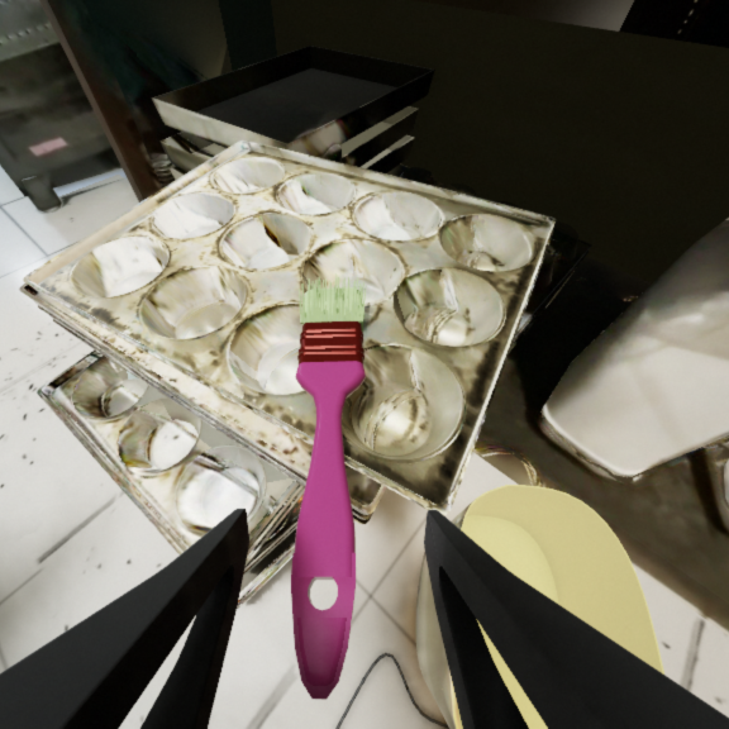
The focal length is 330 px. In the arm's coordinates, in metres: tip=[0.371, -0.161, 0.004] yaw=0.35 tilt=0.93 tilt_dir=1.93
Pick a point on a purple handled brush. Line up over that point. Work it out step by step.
Purple handled brush: at (318, 520)
Where the gripper would land: (337, 540)
Gap right in the image ≈ -0.008 m
Gap up in the image ≈ 0.007 m
Image right, in the arm's axes = (cos(yaw), sin(yaw)) = (cos(0.35), sin(0.35)) = (0.939, 0.343)
Image up, in the arm's axes = (-sin(yaw), cos(yaw)) = (-0.343, 0.939)
Move = gap right · image right + gap up · image up = -0.008 · (0.939, 0.343) + 0.007 · (-0.343, 0.939) = (-0.010, 0.004) m
Target = tip + move = (0.371, -0.161) + (-0.010, 0.004) = (0.361, -0.157) m
Length of the move = √((-0.010)² + 0.004²) = 0.011 m
Already lined up (within 0.02 m)? 0.011 < 0.02, so yes
